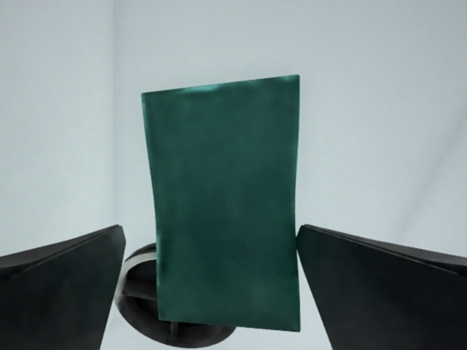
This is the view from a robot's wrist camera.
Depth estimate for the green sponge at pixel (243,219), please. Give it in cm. Approximately 13.2 centimeters
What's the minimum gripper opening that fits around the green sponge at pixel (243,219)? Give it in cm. Approximately 6.3 centimeters
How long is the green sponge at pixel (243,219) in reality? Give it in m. Approximately 0.110 meters
